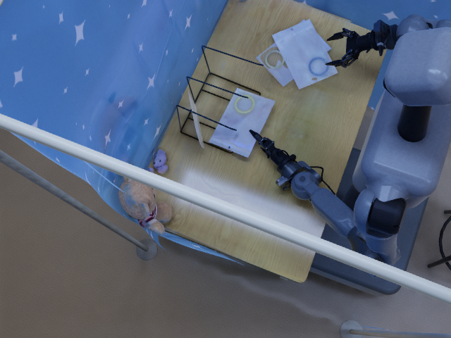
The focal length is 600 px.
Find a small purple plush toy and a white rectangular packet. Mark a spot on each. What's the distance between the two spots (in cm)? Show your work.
Small purple plush toy: at (163, 169), depth ≈ 216.2 cm
White rectangular packet: at (239, 119), depth ≈ 217.4 cm
Difference in the image plane ≈ 33.0 cm
Depth difference = 217.4 - 216.2 = 1.2 cm
Distance = sqrt(difference in the image plane^2 + depth difference^2) = sqrt(33.0^2 + 1.2^2) = 33.0 cm
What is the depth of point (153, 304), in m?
2.789
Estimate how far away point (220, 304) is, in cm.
277.0
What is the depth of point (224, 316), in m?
2.755
